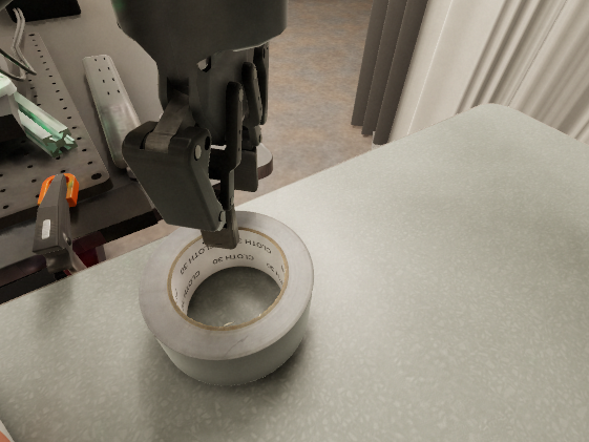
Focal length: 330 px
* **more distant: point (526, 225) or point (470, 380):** point (526, 225)
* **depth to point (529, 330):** 26.0cm
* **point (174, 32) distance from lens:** 12.0cm
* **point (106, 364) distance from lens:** 23.4cm
